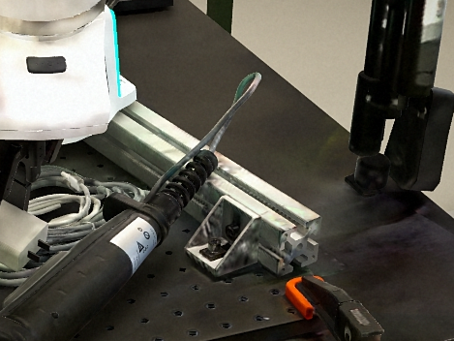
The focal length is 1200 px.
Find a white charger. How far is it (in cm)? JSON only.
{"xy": [12, 242], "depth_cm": 79.6}
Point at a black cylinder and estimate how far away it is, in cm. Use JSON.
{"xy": [114, 246], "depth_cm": 82.3}
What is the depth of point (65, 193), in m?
0.989
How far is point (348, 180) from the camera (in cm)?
102.5
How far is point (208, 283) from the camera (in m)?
0.872
